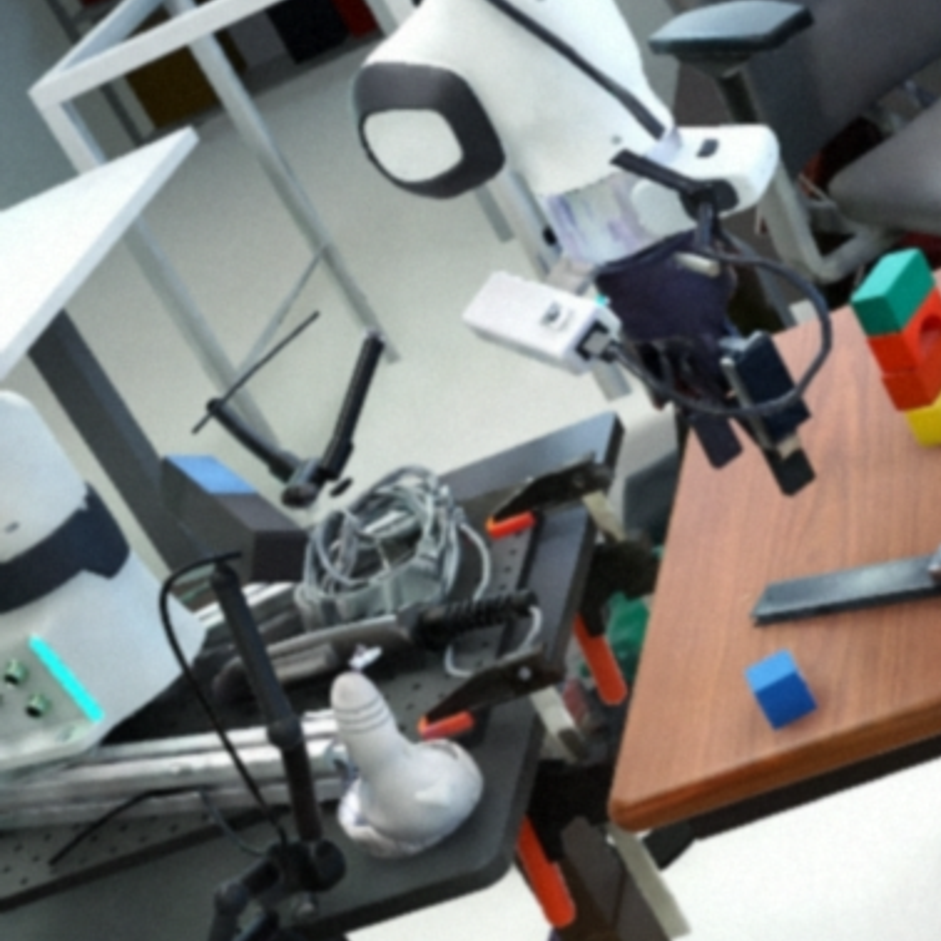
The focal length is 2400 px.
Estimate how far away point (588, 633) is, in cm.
186.6
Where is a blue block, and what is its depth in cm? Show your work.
Position in the image: (775, 678)
Edges: (765, 659), (795, 719)
Size in the image = sqrt((795 - 765)^2 + (719 - 659)^2) = 67 px
Actual size: about 3.9 cm
Depth = focal length * actual size / size in the image = 2400 * 3.9 / 67 = 139.7 cm
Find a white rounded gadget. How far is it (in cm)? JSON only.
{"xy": [387, 800], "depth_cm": 148.7}
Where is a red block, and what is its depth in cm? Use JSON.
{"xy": [907, 397], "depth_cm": 159.8}
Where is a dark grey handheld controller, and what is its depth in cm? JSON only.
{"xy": [426, 583], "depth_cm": 175.8}
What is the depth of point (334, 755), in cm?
157.6
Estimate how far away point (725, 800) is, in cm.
139.4
